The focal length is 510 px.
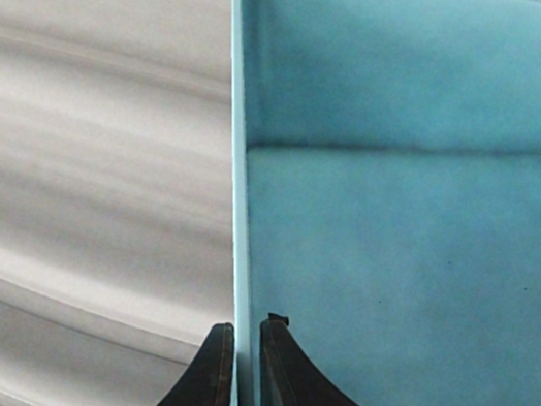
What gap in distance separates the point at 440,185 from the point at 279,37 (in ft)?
0.37

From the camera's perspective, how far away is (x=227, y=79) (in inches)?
16.50

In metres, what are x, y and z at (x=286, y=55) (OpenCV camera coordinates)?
(0.007, -0.065, 0.215)

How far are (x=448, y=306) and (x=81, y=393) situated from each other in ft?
0.87

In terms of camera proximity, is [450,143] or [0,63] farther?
[0,63]

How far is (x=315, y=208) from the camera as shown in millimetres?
235

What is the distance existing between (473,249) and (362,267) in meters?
0.06

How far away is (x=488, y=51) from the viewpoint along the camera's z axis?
8.58 inches

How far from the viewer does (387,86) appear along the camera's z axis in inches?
9.11

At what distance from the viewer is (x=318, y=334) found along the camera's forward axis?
7.83 inches

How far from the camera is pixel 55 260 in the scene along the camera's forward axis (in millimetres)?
325

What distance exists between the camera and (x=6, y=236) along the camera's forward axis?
323 mm

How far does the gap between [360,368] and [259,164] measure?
0.357 ft

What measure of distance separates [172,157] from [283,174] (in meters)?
0.12

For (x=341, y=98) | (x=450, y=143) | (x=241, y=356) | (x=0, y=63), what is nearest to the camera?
(x=241, y=356)

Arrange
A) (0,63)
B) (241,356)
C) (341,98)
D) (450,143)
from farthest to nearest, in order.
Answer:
(0,63), (450,143), (341,98), (241,356)

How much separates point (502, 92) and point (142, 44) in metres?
0.30

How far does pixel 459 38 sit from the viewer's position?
0.21 metres

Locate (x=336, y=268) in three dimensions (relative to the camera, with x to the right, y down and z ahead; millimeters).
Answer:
(28, 28, 218)

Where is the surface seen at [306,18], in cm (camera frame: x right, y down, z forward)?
(1.5, -7.7, 20.1)

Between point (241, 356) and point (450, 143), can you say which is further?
point (450, 143)

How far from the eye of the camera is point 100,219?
1.242ft
